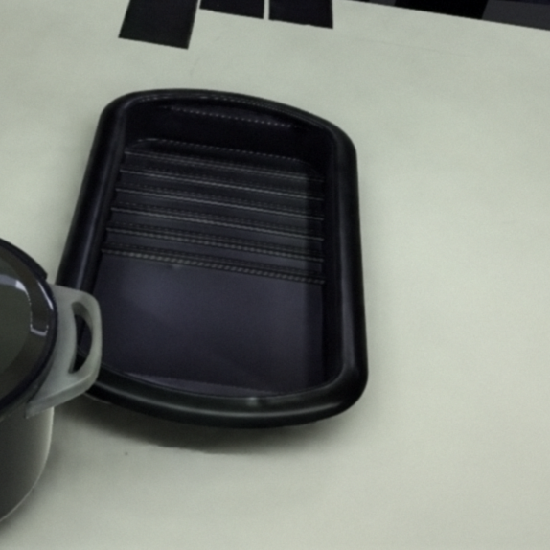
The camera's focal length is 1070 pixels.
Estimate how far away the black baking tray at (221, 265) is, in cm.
55.6
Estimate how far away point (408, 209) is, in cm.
65.2
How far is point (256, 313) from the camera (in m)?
0.562
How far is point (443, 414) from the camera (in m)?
0.531
